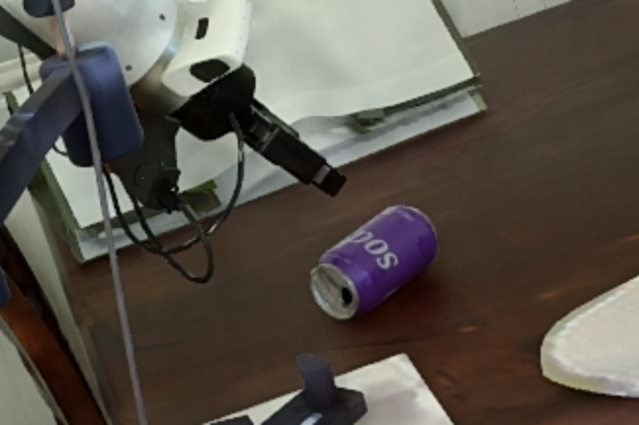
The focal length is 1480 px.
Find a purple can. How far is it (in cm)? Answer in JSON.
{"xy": [368, 272], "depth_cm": 132.3}
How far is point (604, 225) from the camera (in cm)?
138.6
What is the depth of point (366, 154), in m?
1.748
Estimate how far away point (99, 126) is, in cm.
95.2
